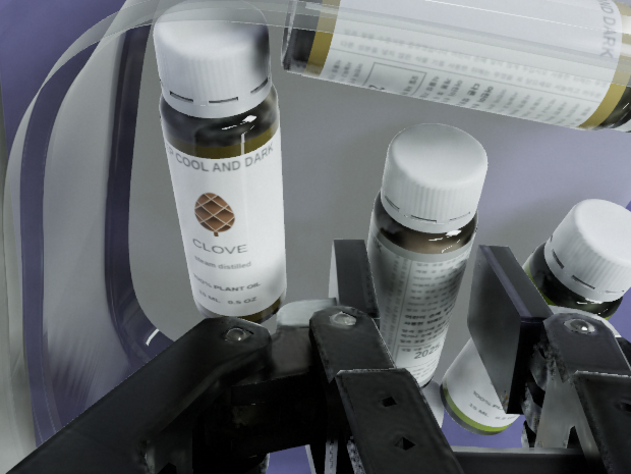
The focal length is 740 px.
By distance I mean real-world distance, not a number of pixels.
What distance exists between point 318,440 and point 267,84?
0.217 ft

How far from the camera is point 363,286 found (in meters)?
0.148

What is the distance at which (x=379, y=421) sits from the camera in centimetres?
9.7

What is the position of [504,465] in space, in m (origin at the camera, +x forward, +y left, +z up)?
(0.101, -0.025, -0.031)

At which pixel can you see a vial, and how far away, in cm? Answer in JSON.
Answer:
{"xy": [213, 177], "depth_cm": 14.6}

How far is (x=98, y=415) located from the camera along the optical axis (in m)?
0.101

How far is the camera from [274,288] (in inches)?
6.99

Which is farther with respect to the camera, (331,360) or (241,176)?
(241,176)

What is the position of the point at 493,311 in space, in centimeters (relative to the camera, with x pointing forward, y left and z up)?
(15.8, -3.7, -1.6)

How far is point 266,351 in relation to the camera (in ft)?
0.400

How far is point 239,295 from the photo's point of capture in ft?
0.565

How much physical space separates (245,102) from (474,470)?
0.075m

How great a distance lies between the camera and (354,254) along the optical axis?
16.2 centimetres

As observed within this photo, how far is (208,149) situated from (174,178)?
1.6cm

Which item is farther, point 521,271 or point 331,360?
point 521,271

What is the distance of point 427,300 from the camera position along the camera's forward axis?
173mm

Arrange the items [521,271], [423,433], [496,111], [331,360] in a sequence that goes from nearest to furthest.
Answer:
[423,433] < [331,360] < [496,111] < [521,271]

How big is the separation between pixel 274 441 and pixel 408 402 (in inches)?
1.38
